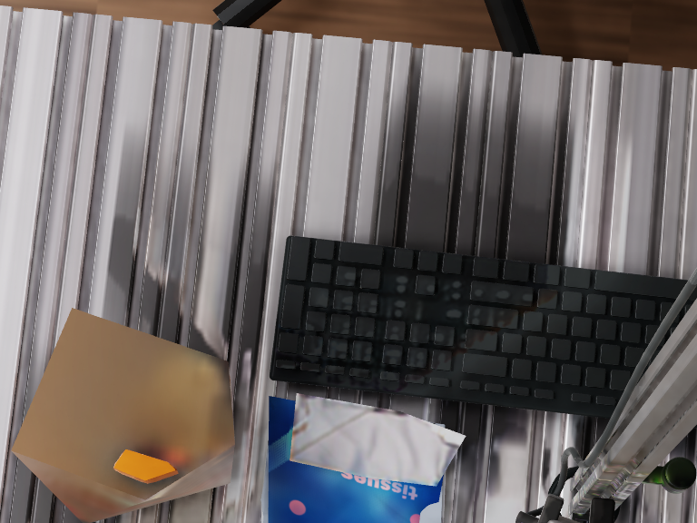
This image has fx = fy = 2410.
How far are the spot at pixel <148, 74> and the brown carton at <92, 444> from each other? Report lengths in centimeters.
36
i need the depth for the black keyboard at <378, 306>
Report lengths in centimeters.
186
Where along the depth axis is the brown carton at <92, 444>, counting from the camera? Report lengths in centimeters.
169
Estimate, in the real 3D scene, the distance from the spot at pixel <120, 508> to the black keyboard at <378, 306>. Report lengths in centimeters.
27
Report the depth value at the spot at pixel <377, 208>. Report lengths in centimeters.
190
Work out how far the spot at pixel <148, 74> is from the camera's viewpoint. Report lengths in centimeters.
192
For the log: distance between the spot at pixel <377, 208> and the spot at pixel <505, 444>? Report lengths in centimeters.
21
